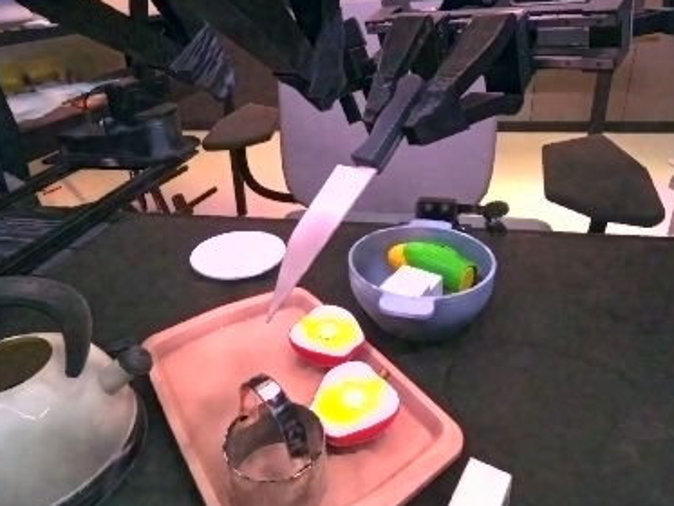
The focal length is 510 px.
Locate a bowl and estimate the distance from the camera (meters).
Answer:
[443,313], 0.380 meters

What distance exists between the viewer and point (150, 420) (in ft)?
1.16

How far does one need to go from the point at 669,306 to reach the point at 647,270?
61mm

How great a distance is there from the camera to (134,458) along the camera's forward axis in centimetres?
32.4

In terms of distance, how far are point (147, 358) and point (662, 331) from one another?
15.21 inches

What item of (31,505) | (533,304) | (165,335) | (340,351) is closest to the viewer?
(31,505)

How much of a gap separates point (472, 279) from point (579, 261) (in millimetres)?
145

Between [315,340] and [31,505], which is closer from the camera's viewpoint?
[31,505]

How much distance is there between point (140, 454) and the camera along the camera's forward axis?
330 millimetres

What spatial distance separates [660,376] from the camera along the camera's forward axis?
37.5cm

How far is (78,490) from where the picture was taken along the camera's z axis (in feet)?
0.96

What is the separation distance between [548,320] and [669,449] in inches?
5.12

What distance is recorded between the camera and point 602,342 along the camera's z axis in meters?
0.41

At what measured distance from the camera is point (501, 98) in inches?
10.21

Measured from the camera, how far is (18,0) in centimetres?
15.5

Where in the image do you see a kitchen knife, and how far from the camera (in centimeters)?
(342, 201), 23.5 centimeters

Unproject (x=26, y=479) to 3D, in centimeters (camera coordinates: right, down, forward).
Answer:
(-16.3, 11.7, 27.3)

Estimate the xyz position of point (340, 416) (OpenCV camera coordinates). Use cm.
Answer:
(0.1, 9.7, 31.9)

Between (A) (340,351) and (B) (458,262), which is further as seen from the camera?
(B) (458,262)
